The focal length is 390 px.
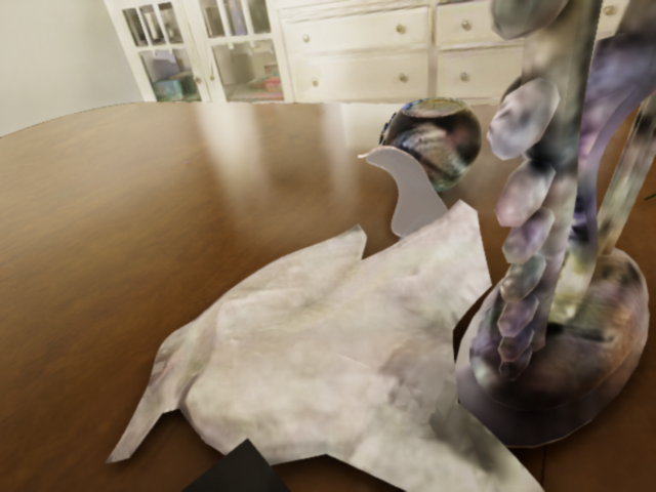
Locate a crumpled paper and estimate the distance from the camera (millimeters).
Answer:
(331, 316), 154 millimeters

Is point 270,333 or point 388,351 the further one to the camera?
point 270,333

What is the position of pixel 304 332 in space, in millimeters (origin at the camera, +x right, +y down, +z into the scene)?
(-9, 33, 149)

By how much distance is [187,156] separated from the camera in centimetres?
41.2

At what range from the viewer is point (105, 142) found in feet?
1.631

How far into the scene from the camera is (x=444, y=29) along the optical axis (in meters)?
1.467

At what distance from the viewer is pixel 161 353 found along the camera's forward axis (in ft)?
0.596

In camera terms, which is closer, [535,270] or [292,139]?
[535,270]

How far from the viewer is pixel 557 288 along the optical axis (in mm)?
144

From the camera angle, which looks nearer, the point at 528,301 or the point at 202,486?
the point at 202,486

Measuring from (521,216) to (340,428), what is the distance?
3.69 inches

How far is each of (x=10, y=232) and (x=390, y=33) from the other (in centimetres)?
164.1

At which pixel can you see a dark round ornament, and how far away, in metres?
[450, 137], 0.237 metres

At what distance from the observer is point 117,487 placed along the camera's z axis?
0.455 ft

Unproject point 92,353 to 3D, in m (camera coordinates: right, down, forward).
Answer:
(-0.118, 0.054, 0.195)

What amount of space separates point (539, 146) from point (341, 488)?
0.119m

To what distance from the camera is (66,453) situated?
152 millimetres

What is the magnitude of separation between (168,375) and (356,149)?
261 mm

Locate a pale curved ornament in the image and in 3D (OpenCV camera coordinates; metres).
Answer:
(408, 213), at (0.044, -0.018, 0.214)

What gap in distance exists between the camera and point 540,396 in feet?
0.398
